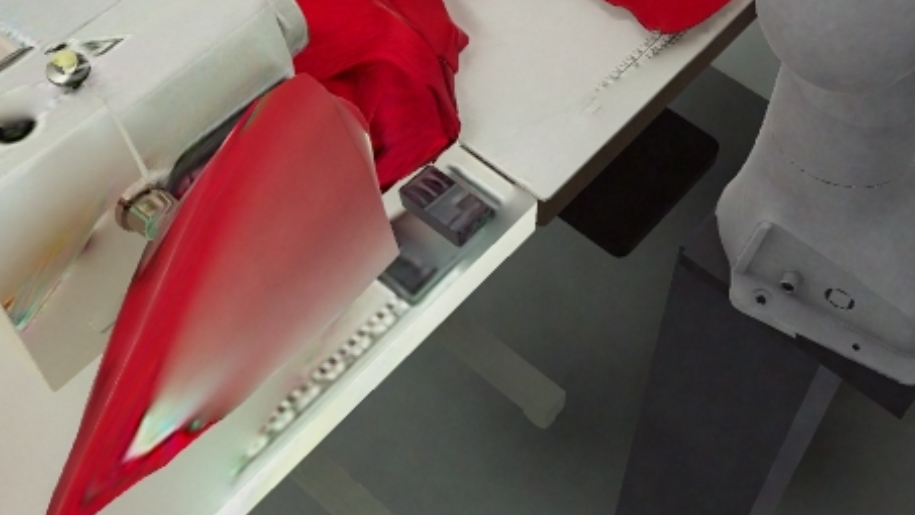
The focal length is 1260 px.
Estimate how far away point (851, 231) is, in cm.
88.8
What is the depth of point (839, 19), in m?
0.658
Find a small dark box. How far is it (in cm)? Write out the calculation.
Pixel: (437, 207)
Edges: (409, 180), (478, 230)
Size in pixels = √((478 - 409)² + (230 - 180)²) = 85 px
Actual size ≈ 6.8 cm
Distance from the camera = focal length × actual size / size in pixels = 1260 × 6.8 / 85 = 100.8 cm
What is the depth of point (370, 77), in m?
1.003
